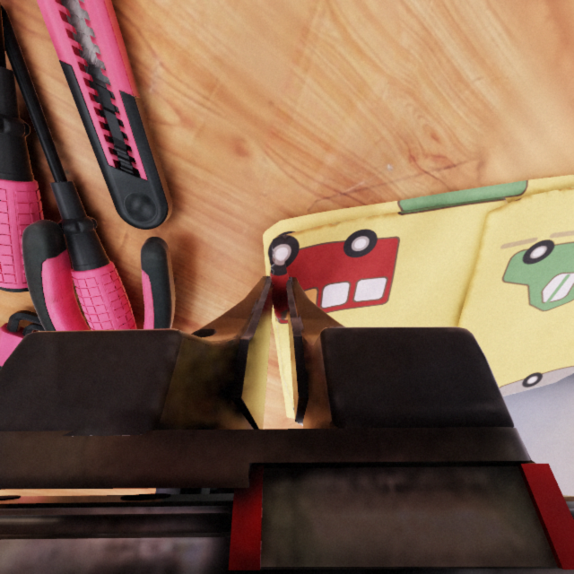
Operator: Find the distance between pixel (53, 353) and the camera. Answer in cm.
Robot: around 3.3 centimetres
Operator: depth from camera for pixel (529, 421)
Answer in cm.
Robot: around 25.6 centimetres
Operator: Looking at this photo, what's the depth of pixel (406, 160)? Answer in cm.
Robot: around 15.5 centimetres
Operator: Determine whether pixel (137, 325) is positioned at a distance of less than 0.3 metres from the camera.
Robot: yep
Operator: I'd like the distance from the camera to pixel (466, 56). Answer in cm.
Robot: around 13.6 centimetres
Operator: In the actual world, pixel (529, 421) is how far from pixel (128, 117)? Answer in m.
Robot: around 0.381 metres
